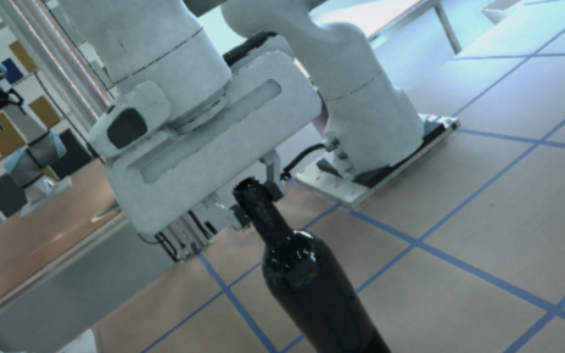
camera distance the point at <335, 56> minus the black wine bottle at pixel <320, 292>: 36.5 cm.
sensor-to-point at <231, 121> distance: 49.2 cm.
lens-to-point at <314, 264> distance: 52.5 cm.
nearer to lens (the point at <91, 7> / the point at <242, 90>): The point at <91, 7>.
range the point at <91, 7> to the point at <231, 121>: 14.3 cm.
camera depth of the point at <202, 122>: 46.7 cm.
